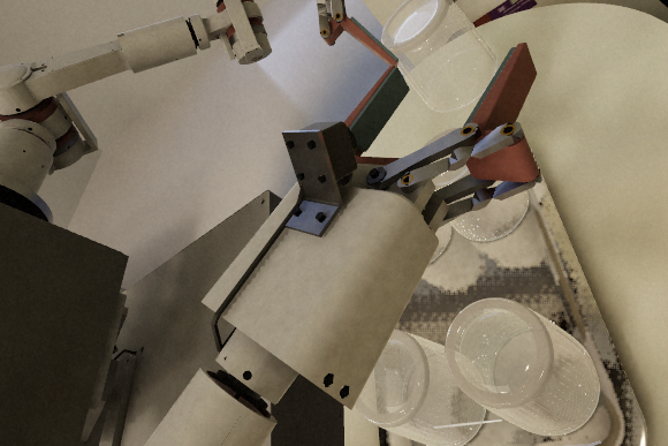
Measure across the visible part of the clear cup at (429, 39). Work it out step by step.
Real span ≈ 11.6 cm
Endpoints: (401, 3), (476, 98)
Span in the image = √((476 - 401)² + (98 - 3)²) = 121 px
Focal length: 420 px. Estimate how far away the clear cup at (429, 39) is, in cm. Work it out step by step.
Distance from the camera = focal length · real span / span in the image = 420 · 11.6 / 121 = 40.3 cm
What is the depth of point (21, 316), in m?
0.489
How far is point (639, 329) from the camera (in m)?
0.305
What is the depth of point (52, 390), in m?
0.477
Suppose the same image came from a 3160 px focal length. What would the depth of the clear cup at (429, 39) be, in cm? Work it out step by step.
Distance from the camera = focal length · real span / span in the image = 3160 · 11.6 / 121 = 302.9 cm
